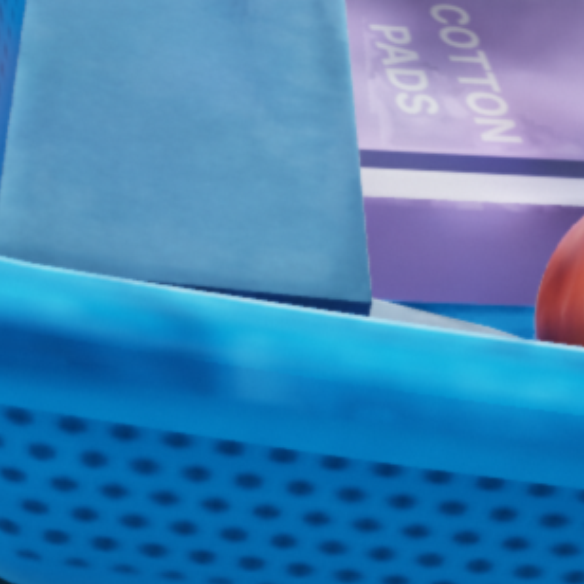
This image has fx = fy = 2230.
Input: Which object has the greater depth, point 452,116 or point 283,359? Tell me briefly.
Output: Checking point 452,116 against point 283,359, the farther from the camera turns out to be point 452,116.
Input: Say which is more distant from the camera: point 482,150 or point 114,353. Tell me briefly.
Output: Between point 482,150 and point 114,353, the greater distance from the camera belongs to point 482,150.
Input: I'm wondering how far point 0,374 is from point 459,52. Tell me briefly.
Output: A string stretched from point 459,52 to point 0,374 would measure 19.7 centimeters.
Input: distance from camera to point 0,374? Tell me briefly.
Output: Seen from the camera, point 0,374 lies at a depth of 25.8 centimeters.
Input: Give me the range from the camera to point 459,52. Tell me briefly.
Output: The depth of point 459,52 is 43.5 centimeters.
